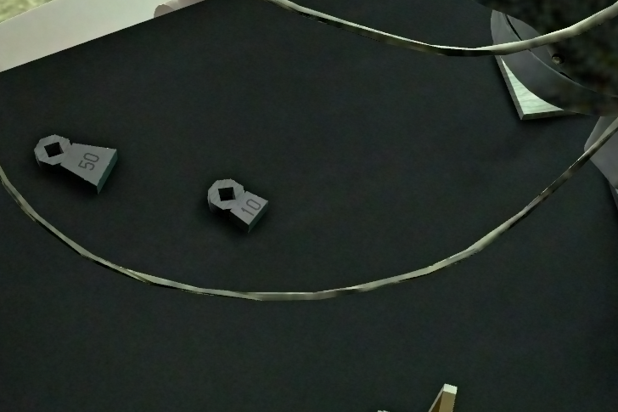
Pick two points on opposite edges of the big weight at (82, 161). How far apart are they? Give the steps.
Physical span: about 5.7 cm
Opposite edges: (39, 142), (109, 173)
Span in pixels = sqrt((109 - 39)^2 + (173 - 142)^2) = 77 px
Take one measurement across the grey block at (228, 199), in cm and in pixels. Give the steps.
Physical span: about 4.3 cm
Opposite edges: (209, 188), (259, 218)
Span in pixels = sqrt((259 - 209)^2 + (218 - 188)^2) = 58 px
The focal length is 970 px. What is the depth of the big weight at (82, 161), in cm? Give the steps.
Distance = focal length * physical span / span in pixels = 970 * 5.7 / 77 = 71.8 cm
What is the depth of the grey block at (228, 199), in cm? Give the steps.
Distance = focal length * physical span / span in pixels = 970 * 4.3 / 58 = 71.9 cm
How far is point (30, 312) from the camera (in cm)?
65.8
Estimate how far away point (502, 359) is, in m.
0.679
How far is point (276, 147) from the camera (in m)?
0.751
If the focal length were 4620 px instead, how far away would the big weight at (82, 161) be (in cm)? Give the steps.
Distance = focal length * physical span / span in pixels = 4620 * 5.7 / 77 = 342.0 cm
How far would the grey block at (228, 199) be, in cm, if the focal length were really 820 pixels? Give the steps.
Distance = focal length * physical span / span in pixels = 820 * 4.3 / 58 = 60.8 cm
